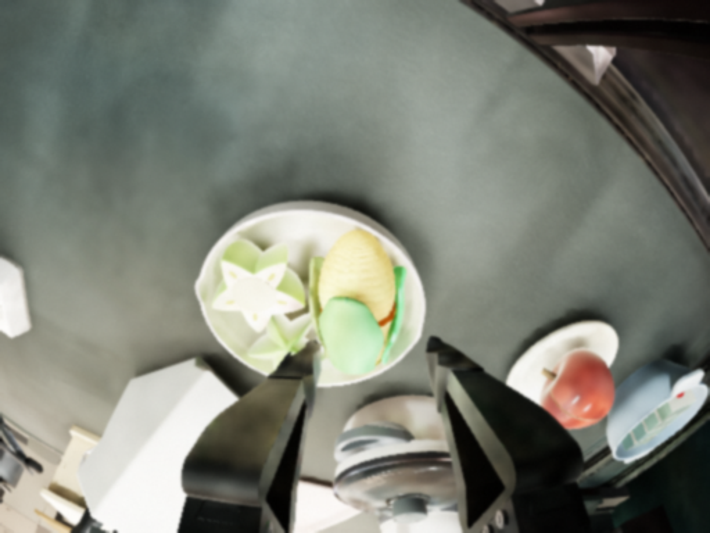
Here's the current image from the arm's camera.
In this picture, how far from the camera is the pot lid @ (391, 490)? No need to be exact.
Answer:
22 cm
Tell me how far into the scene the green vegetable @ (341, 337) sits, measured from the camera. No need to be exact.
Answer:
17 cm
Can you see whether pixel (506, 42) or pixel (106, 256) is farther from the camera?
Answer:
Pixel (106, 256)
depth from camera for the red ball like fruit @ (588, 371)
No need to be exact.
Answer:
20 cm
